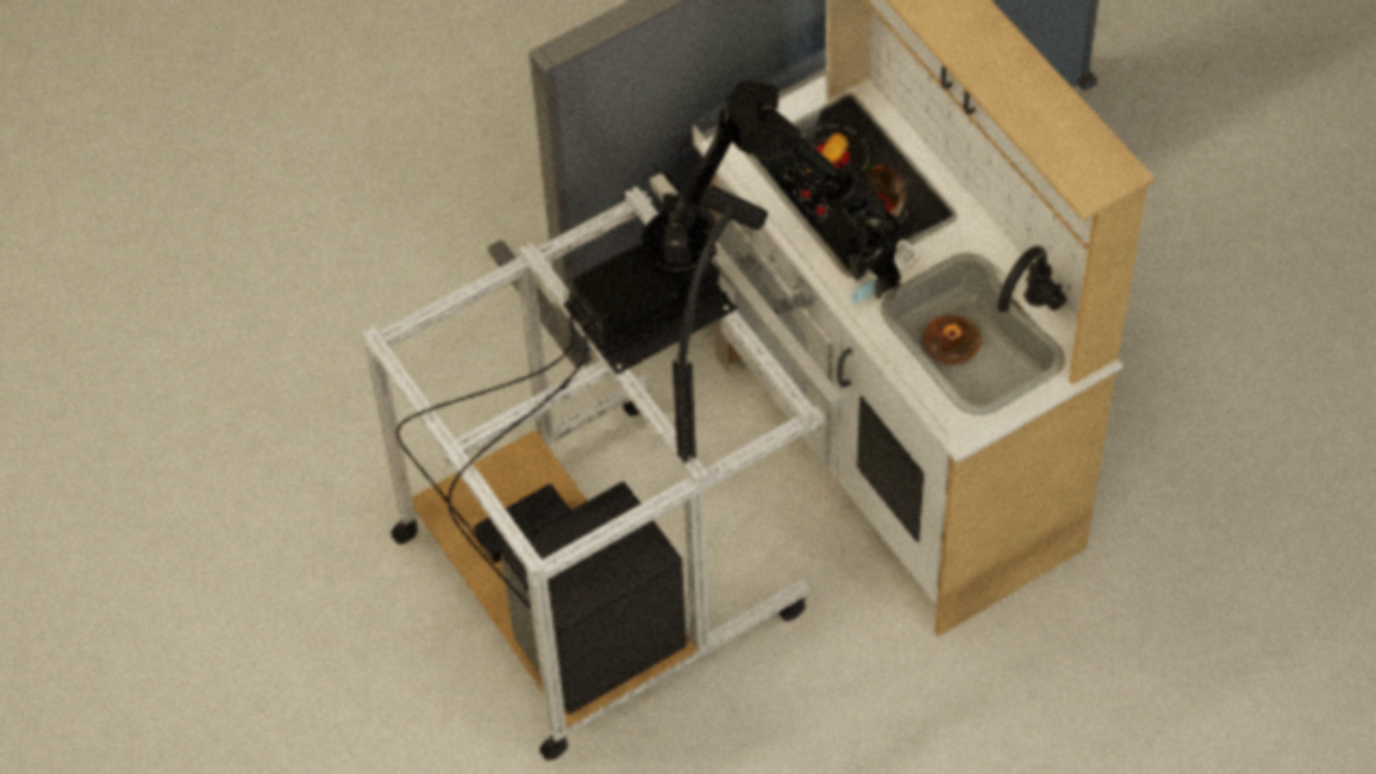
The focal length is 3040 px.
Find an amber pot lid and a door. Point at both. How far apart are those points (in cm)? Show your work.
Amber pot lid: at (951, 345), depth ~ 433.4 cm
Door: at (871, 459), depth ~ 446.9 cm
Gap across the image ~ 19.6 cm
Depth gap = 446.9 - 433.4 = 13.5 cm
Total distance = sqrt(gap across the image**2 + depth gap**2) = sqrt(19.6**2 + 13.5**2) = 23.8 cm
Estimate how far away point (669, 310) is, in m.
4.249
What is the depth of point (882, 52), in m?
4.441
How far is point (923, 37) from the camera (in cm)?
401.7
